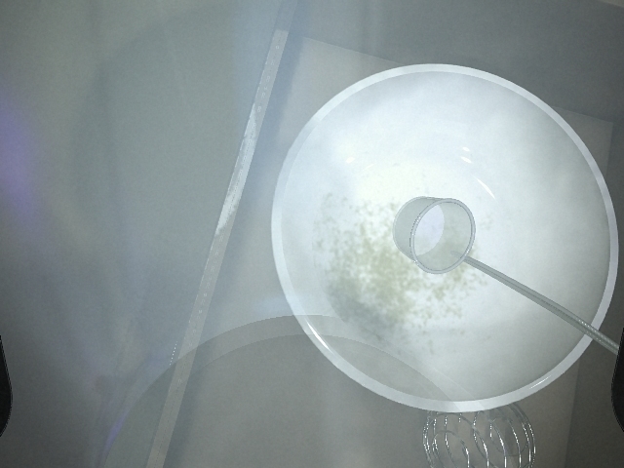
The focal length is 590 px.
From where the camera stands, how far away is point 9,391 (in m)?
0.072

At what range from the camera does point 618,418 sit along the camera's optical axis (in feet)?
0.232

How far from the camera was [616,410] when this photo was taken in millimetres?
71

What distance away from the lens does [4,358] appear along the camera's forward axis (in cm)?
7.1

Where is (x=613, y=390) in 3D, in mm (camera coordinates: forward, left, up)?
(72, -37, -19)

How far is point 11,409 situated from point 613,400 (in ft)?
0.241

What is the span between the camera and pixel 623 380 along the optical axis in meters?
0.070

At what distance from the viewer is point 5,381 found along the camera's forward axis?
7.1cm

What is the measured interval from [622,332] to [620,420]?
1.0 cm

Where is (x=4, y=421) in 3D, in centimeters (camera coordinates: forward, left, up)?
(7.1, 3.7, -2.2)

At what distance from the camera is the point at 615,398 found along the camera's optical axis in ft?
0.234

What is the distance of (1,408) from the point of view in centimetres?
7.0

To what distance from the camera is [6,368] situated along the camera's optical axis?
0.071 metres

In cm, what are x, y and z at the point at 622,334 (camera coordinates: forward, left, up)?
(7.0, -3.7, -1.2)
